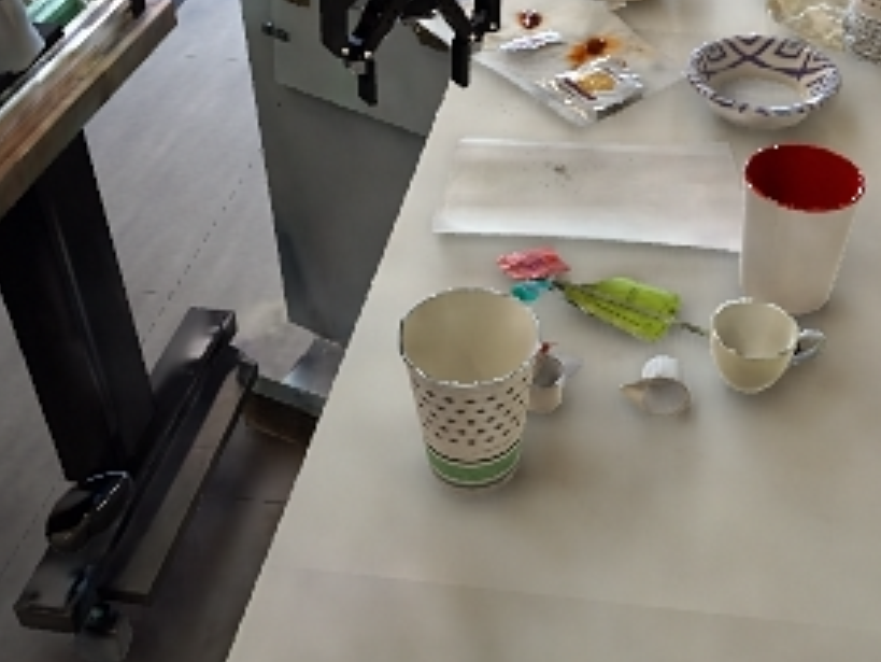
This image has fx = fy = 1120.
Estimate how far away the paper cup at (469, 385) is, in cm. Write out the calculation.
Physical size ≈ 13.2 cm
Edges: (469, 287), (469, 493)
Apparent size = 493 − 287 = 206 px
Distance from the camera = focal length × physical size ÷ apparent size = 1120 × 13.2 ÷ 206 = 71.8 cm
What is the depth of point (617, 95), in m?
1.12
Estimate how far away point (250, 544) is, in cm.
172.5
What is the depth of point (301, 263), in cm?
186.8
